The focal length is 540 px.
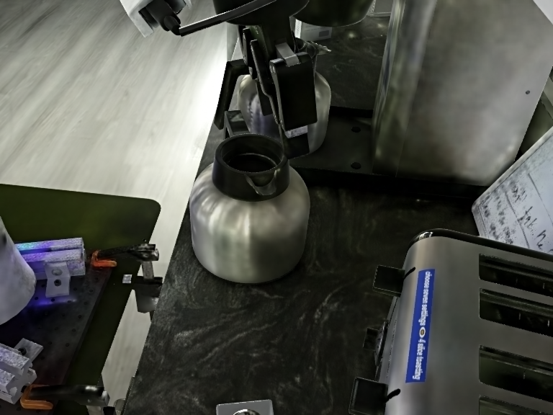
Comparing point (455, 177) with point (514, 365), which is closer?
point (514, 365)

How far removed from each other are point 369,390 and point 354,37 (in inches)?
43.94

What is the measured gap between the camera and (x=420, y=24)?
72.6 centimetres

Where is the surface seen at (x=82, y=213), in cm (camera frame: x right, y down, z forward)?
(-36.1, 1.1, 99.4)

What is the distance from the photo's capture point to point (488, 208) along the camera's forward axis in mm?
835

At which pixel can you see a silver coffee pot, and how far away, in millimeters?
(267, 200), 672 millimeters

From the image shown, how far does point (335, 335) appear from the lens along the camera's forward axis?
0.674 m

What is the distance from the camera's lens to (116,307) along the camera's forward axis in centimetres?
83.6

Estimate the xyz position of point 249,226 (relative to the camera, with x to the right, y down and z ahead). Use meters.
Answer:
(-0.033, 0.024, 0.663)

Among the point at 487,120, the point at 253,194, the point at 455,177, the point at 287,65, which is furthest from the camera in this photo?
the point at 455,177

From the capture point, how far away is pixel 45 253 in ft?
2.730

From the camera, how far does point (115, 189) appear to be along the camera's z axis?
2205 mm

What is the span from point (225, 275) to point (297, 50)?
37.8 cm

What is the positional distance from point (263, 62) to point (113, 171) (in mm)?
1998

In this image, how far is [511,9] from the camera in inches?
27.05

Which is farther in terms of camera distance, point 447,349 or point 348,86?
point 348,86

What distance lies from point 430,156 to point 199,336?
0.453 meters

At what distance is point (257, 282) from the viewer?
724 mm
